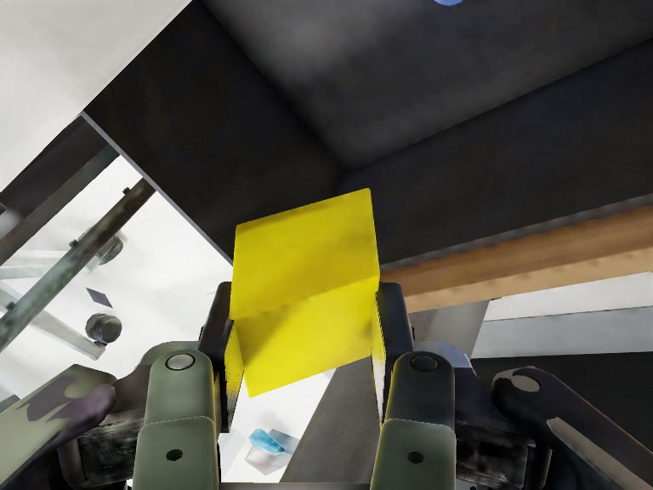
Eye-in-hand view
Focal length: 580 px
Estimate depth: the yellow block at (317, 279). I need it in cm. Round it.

Depth: 14 cm.

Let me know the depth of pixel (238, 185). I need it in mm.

About 311 mm from the camera.

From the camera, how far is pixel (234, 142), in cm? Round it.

Close to 32 cm.

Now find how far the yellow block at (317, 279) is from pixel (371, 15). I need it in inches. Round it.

They're about 7 in apart.

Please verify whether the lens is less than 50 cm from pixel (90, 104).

yes

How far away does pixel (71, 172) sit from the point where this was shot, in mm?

323 mm, roughly.

